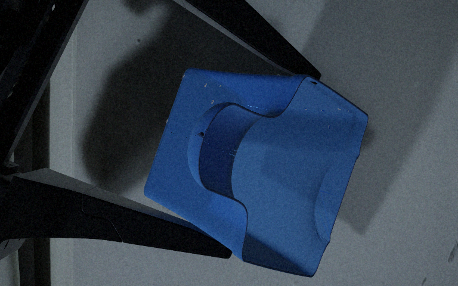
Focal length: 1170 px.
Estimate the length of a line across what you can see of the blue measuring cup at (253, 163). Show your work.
Actual size ≈ 5.5 cm
Edge pixels: (225, 246), (284, 75)
Size in pixels = √((284 - 225)² + (246 - 75)²) = 181 px
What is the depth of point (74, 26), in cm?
37.7
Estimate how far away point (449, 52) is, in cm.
44.3
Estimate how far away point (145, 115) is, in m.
0.466
